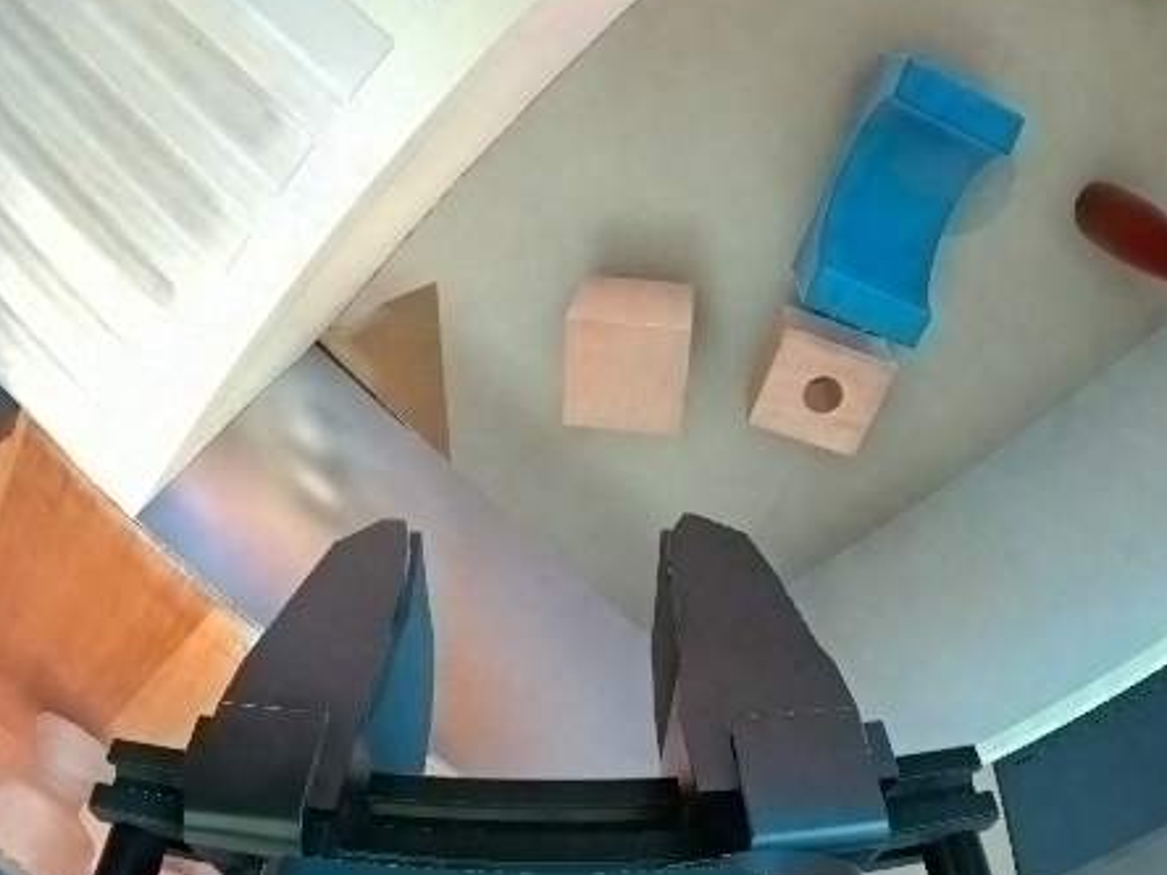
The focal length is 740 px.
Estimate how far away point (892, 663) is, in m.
0.173
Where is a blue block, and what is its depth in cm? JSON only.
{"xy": [881, 271], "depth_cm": 15.7}
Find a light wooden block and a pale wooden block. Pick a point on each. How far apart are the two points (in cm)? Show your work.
Light wooden block: at (611, 340), depth: about 16.8 cm
Pale wooden block: at (866, 361), depth: about 17.2 cm
Difference across the image: about 6.4 cm
Depth difference = 17.2 - 16.8 = 0.4 cm
Straight-line distance = sqrt(difference across the image^2 + depth difference^2) = sqrt(6.4^2 + 0.4^2) = 6.4 cm
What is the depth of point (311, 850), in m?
0.058
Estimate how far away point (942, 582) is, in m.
0.179
